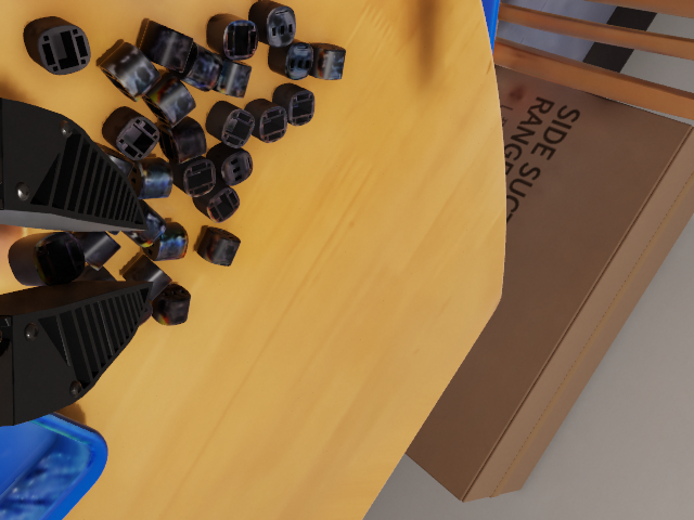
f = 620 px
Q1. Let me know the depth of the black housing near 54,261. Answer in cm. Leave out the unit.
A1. 18.3

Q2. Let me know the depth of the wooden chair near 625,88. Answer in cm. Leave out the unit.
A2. 84.2

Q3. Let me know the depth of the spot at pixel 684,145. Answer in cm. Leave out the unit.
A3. 133.1

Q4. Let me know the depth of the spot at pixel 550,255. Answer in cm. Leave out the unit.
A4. 142.9

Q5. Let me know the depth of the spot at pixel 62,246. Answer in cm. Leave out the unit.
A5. 17.8

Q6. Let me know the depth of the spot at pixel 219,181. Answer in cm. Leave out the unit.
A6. 26.6

